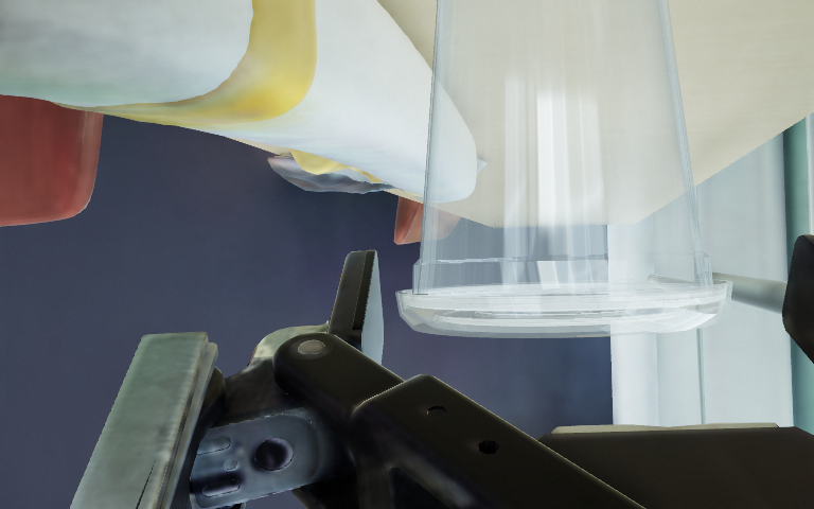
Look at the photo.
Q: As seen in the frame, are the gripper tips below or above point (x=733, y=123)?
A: below
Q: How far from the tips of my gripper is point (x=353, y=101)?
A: around 91 mm
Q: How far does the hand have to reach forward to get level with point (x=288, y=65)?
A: around 13 mm
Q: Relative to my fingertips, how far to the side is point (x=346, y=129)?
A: left: 60 mm
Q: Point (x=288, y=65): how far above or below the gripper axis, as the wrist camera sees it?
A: up: 41 mm
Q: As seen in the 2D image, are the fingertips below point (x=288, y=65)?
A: yes
